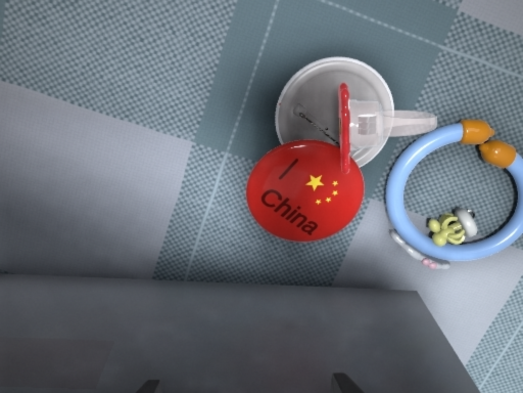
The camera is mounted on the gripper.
**Question:** gripper axis vs the red round badge @ (305,183): inside 0.69 inches?
1. No
2. Yes
**Answer:** 1.

**Question:** How distant is the red clear trinket @ (374,125) from the gripper fingertips?
1. 1.6 inches
2. 0.8 inches
3. 0.3 inches
4. 3.6 inches
**Answer:** 4.

**Question:** Gripper vs the spot at (92,153) in the camera picture: move up or move down to point straight at it?
1. up
2. down
**Answer:** 1.

**Question:** Tell me the distance from the viewpoint to the light blue bangle @ (492,156).
1. 11.0 inches
2. 6.8 inches
**Answer:** 2.

**Question:** Does the end effector have to travel left to line up with the light blue bangle @ (492,156)?
1. No
2. Yes
**Answer:** 1.

